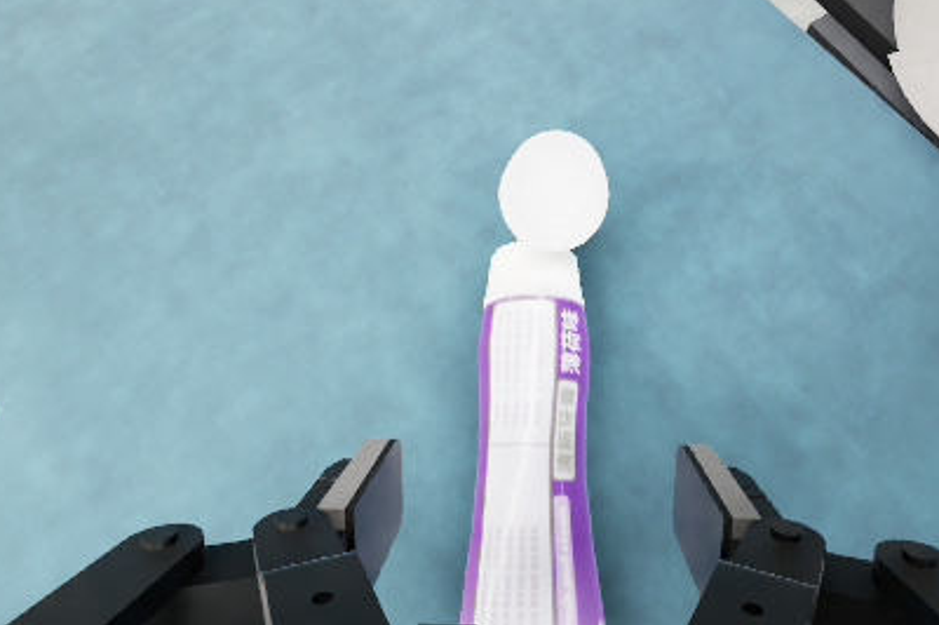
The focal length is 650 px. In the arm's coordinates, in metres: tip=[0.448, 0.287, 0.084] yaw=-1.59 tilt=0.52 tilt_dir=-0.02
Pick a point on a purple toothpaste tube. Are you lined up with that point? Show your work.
Purple toothpaste tube: pixel (538, 508)
Going straight down, the gripper lands at: (537, 492)
Gap right in the picture ~ 0.000 m
Gap up in the picture ~ -0.005 m
Picture right, in the arm's axes = (cos(yaw), sin(yaw)) = (cos(-1.59), sin(-1.59)) = (-0.019, -1.000)
Picture up, in the arm's axes = (-sin(yaw), cos(yaw)) = (1.000, -0.019)
Move = gap right * picture right + gap up * picture up = 0.000 * (-0.019, -1.000) + (-0.005) * (1.000, -0.019) = (-0.005, 0.000) m
Goal = tip + move = (0.448, 0.287) + (-0.005, 0.000) = (0.443, 0.287) m
Distance to move = sqrt((-0.005)**2 + 0.000**2) = 0.005 m
Lined up (within 0.02 m)? 0.005 < 0.02, so yes
